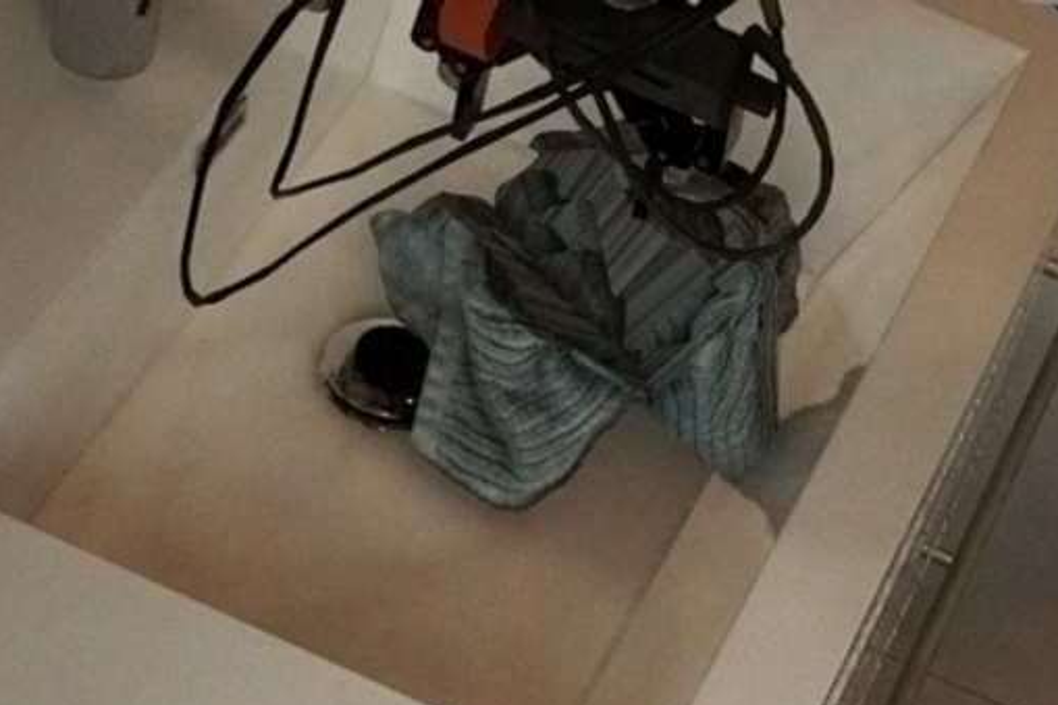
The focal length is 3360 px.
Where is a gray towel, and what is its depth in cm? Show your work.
Location: (570, 290)
Edge pixels: (421, 338), (796, 281)
Size in the image = √((796 - 421)² + (338 - 281)²) = 379 px
True size ≈ 18.7 cm
Distance = focal length · true size / size in the image = 3360 · 18.7 / 379 = 165.8 cm
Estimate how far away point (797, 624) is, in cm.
144.7
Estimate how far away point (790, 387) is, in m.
1.658
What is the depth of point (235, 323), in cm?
166.9
